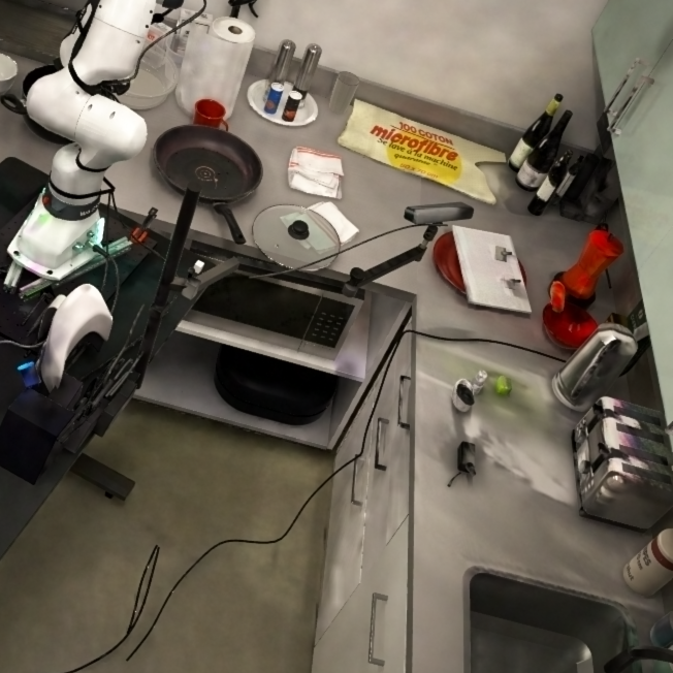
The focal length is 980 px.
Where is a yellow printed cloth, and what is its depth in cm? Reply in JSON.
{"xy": [457, 164], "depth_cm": 311.5}
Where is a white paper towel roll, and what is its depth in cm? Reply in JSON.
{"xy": [214, 73], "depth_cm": 282.2}
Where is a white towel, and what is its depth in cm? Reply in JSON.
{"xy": [344, 225], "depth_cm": 275.7}
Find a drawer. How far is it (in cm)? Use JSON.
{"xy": [344, 487], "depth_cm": 301.2}
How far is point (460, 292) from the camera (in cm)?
273.7
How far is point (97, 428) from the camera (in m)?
1.980
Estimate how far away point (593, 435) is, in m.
2.356
